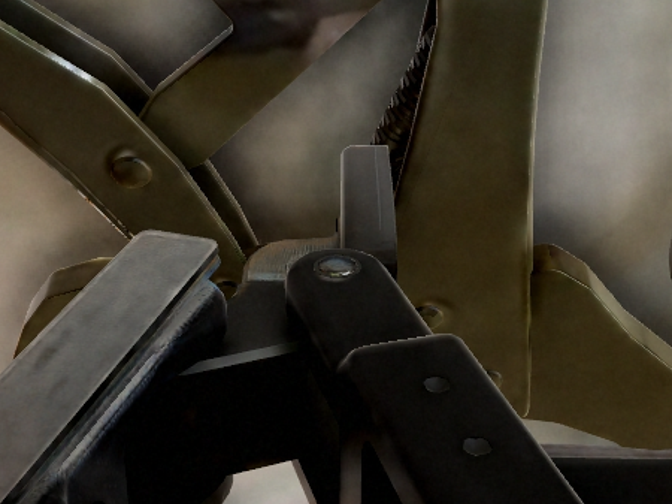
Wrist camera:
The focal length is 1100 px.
How far does the camera sit from pixel (647,443) (cm)? Just the number. -> 22.1
Determine whether pixel (529,356) or pixel (20,379) is closer to the camera. -> pixel (20,379)
What depth would a depth sensor at the camera report for pixel (381,252) (cm)? Just the number. -> 13.2
Which of pixel (88,278) and pixel (132,249) is the camera farther from? -> pixel (88,278)
i need the depth for pixel (217,425)
(Unit: cm) Just the number. -> 12.1
